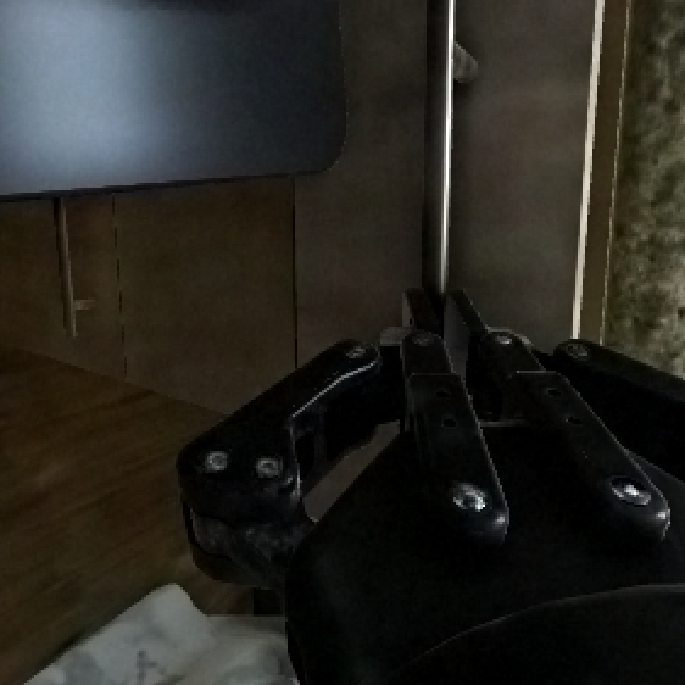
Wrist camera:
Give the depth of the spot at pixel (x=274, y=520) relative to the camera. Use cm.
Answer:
About 8.7 centimetres.
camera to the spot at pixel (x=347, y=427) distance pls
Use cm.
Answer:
Depth: 13.0 centimetres.
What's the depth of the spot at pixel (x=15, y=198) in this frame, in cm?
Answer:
7.9 centimetres, roughly.
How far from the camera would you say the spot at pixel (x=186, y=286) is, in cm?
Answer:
40.3 centimetres from the camera.
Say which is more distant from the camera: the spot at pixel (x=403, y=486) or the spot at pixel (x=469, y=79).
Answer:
The spot at pixel (x=469, y=79) is further away.
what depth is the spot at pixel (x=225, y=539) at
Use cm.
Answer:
It's about 9.0 centimetres away.
